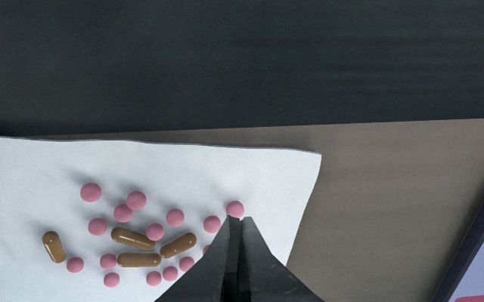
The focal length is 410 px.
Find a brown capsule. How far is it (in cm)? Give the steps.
Location: (122, 235)
Edge pixels: (111, 231), (155, 245)
Size in the image = sqrt((155 - 111)^2 + (245 - 231)^2) = 46 px
Physical size: about 2.1 cm
Depth = focal length * physical size / size in the image = 410 * 2.1 / 46 = 18.7 cm
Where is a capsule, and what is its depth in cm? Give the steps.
Location: (145, 261)
Edge pixels: (116, 259), (161, 259)
Size in the image = 161 - 116 = 45 px
Physical size: about 2.1 cm
Depth = focal length * physical size / size in the image = 410 * 2.1 / 45 = 19.1 cm
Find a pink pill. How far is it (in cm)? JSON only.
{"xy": [92, 196], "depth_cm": 15.9}
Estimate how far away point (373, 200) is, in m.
0.18
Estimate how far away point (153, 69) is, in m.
0.13
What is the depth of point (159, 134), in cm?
15.0
